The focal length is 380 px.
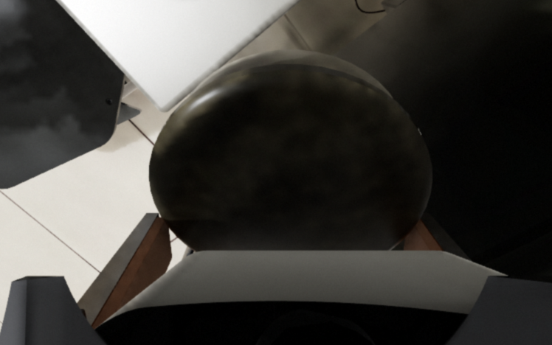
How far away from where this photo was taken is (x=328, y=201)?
0.10 meters

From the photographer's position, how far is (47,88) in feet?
2.39

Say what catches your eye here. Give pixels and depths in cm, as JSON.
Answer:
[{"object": "black burner cap", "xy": [319, 174], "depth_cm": 9.5}]

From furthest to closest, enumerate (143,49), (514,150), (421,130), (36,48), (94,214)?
(94,214) > (36,48) > (421,130) > (514,150) > (143,49)

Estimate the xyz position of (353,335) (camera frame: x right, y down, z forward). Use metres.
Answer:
(0.006, 0.013, 0.032)

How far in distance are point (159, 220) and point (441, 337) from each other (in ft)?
0.32

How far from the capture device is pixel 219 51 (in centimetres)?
19.1

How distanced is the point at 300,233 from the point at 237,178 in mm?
26

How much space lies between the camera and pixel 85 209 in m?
1.24

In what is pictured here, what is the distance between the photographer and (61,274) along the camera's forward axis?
137.0 centimetres

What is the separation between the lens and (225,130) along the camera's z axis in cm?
9.0

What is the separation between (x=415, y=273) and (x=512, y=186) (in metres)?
0.25

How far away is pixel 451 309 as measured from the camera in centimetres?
1.6

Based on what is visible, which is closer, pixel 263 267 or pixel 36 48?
pixel 263 267

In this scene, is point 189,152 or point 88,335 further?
point 189,152

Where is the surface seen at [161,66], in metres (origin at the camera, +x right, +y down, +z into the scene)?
(-0.058, -0.054, 0.196)

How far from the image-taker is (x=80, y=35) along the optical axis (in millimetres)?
680
